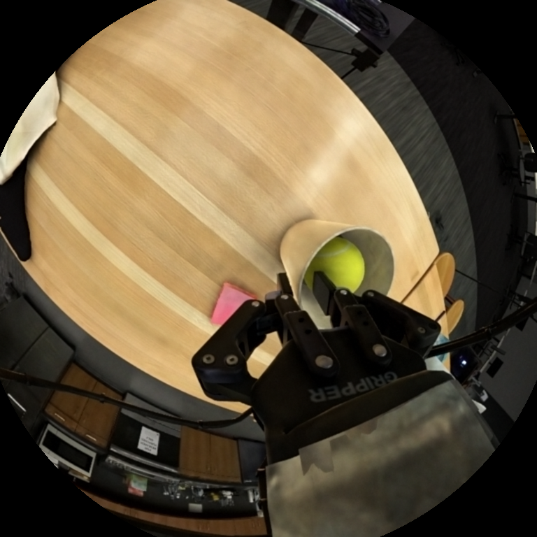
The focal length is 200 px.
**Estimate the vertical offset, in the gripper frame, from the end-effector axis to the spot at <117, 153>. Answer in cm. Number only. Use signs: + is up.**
14.4

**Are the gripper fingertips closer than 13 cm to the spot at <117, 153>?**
no

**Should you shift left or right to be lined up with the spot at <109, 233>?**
left

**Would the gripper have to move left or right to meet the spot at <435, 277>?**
right

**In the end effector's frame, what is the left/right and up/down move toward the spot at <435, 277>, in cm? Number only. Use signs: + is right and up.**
37.8, -8.3

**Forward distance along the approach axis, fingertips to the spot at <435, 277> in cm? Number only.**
13.7

